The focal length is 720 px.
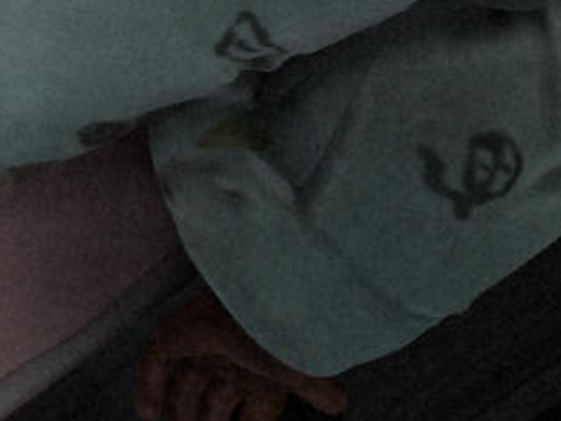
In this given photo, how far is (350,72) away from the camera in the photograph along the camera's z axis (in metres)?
0.125

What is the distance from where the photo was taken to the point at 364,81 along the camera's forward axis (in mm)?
122

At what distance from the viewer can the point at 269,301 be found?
0.416ft

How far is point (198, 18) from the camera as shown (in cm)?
9.9

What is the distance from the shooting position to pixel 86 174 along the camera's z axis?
0.152 meters

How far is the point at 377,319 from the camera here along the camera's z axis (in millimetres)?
127

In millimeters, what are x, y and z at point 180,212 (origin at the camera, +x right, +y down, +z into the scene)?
(-18, 0, 127)

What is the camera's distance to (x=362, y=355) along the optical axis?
13.4 centimetres

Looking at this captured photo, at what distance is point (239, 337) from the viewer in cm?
14.1

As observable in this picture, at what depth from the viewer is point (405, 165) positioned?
119 millimetres

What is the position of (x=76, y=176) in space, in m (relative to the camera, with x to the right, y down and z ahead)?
(-0.044, -0.007, 0.152)
